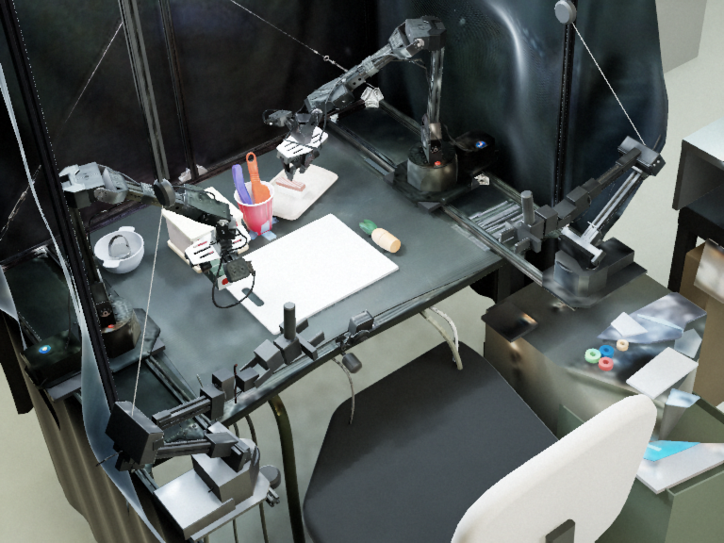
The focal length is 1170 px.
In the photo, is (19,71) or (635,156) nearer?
(19,71)

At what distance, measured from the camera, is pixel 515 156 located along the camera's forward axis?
3074 mm

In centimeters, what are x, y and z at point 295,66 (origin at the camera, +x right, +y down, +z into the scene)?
(-17.9, -55.1, 313.3)

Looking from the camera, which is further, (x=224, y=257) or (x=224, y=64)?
(x=224, y=64)

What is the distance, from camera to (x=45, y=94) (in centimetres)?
270.7

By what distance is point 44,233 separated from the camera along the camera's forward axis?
2.906 metres

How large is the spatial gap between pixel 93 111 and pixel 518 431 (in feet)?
4.154

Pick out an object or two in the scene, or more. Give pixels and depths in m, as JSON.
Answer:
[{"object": "orange-red utensil", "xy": [259, 193], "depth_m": 2.906}]

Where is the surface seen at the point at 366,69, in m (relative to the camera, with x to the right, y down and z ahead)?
(0.010, -0.477, 2.751)

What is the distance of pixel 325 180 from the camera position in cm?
308.1

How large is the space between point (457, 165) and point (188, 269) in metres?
0.744

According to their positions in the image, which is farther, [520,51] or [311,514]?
[520,51]

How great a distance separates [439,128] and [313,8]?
0.500m

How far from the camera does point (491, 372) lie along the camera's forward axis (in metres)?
2.838

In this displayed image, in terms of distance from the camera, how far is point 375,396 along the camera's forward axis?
110.05 inches

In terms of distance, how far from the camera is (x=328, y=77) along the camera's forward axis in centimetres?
322.8

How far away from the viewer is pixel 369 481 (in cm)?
259.7

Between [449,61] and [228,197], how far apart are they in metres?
0.677
